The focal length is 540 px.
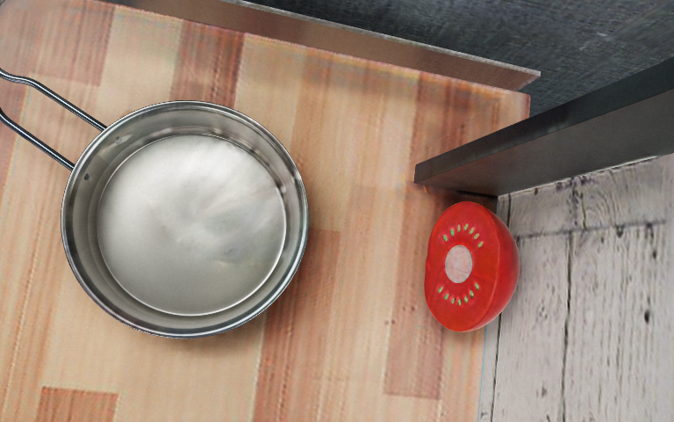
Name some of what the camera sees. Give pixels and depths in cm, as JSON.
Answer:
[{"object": "red toy food", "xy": [464, 251], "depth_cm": 24.6}, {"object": "silver pot", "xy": [155, 192], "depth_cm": 24.8}]

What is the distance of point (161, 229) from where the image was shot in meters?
0.247

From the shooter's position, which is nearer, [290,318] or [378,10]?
[290,318]

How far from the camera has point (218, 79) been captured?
0.261 meters

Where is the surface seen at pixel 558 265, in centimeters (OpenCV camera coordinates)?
(9.2, 2.3, 22.2)

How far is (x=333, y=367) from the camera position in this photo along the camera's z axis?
256 mm

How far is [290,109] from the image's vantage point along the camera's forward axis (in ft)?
0.876

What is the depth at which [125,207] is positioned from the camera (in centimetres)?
24.5

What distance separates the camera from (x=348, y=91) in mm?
274

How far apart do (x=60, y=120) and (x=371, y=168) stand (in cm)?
14.8

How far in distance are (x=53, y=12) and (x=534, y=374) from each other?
0.885 ft

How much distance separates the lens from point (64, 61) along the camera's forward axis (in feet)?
0.813

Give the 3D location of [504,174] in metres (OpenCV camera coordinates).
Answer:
(0.072, -0.016, 0.231)

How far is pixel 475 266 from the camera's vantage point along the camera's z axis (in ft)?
0.788

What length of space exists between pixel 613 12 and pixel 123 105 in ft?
0.931

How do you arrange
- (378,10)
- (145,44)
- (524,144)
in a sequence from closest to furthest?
(524,144) → (145,44) → (378,10)

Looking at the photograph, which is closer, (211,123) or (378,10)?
(211,123)

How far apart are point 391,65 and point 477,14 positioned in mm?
101
